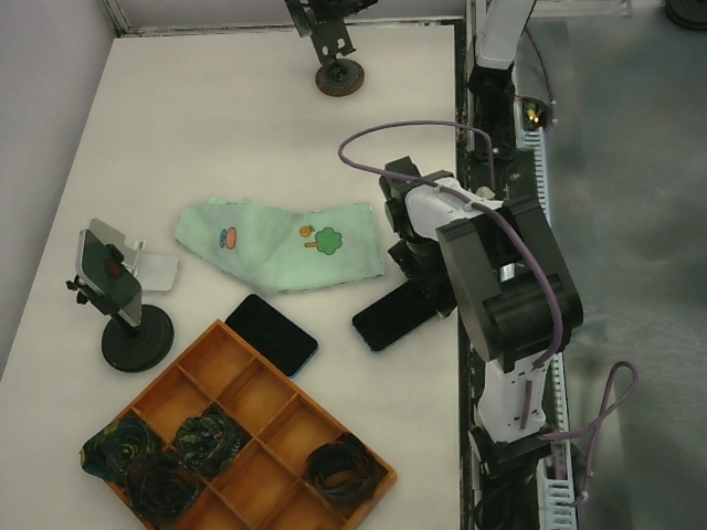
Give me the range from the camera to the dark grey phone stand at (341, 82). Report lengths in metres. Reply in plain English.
Around 1.282 metres.
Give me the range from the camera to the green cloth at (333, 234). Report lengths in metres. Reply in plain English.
Around 1.121 metres.
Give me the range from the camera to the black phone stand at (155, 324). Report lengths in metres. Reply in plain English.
Around 1.059 metres.
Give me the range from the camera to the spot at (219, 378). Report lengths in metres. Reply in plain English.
Around 1.020 metres.
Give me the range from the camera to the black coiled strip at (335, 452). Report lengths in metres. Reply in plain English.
Around 0.914 metres.
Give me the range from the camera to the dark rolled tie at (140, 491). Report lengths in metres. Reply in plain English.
Around 0.891 metres.
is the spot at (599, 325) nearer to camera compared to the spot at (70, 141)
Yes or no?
Yes
